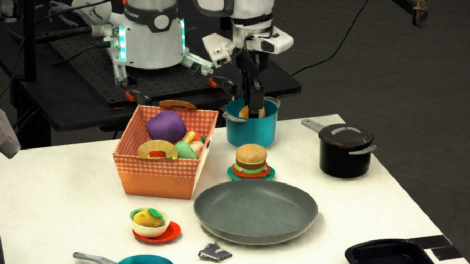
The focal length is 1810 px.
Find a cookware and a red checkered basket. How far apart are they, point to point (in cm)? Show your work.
Cookware: pixel (341, 130), depth ≈ 382.9 cm
Red checkered basket: pixel (140, 180), depth ≈ 371.3 cm
Difference across the image ≈ 42.8 cm
Depth difference = 382.9 - 371.3 = 11.6 cm
Distance = sqrt(difference across the image^2 + depth difference^2) = sqrt(42.8^2 + 11.6^2) = 44.3 cm
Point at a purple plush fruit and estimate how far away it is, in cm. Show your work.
Pixel: (165, 123)
Edge pixels: (149, 136), (182, 120)
Span in pixels = sqrt((182 - 149)^2 + (136 - 120)^2) = 37 px
Actual span ≈ 7.7 cm
Depth = focal length * actual span / span in pixels = 1810 * 7.7 / 37 = 376.7 cm
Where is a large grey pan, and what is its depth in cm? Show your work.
Pixel: (268, 216)
Edge pixels: (194, 211), (317, 211)
Span in pixels = 317 - 194 = 123 px
Actual span ≈ 24.7 cm
Depth = focal length * actual span / span in pixels = 1810 * 24.7 / 123 = 363.5 cm
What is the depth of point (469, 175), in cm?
562.2
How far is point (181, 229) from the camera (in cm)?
361.3
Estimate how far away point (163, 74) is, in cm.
419.2
